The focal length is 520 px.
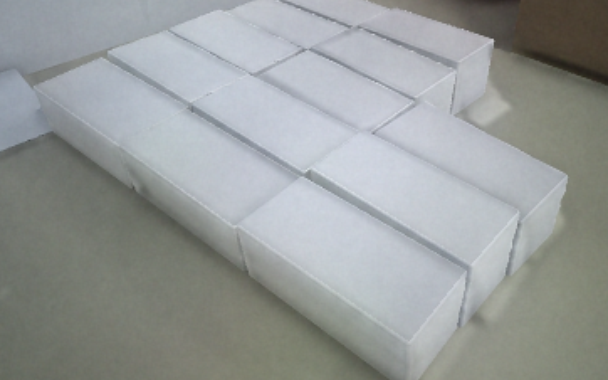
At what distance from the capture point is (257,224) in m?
0.192

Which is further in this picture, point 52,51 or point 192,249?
point 52,51

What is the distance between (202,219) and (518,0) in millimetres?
382

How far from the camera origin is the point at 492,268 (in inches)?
7.57

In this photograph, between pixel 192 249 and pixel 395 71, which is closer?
pixel 192 249

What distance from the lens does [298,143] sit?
228 millimetres

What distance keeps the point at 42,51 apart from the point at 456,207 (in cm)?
28.4

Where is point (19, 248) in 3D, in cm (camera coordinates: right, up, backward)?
(-11.9, -2.4, -22.4)

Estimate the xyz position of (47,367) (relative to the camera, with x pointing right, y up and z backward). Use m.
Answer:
(-0.087, -0.060, -0.182)

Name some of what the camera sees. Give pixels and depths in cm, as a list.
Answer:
- small white slab (0, 106): 29.9 cm

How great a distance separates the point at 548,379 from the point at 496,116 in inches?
6.73

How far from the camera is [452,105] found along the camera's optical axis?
29.9 cm

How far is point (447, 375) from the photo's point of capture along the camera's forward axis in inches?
7.03

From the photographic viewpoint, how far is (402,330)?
15.8 cm

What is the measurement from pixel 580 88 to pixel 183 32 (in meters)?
0.258

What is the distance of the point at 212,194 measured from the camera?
0.209m

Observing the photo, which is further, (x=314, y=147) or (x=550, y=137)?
(x=550, y=137)

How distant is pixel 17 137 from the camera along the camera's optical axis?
11.07 inches
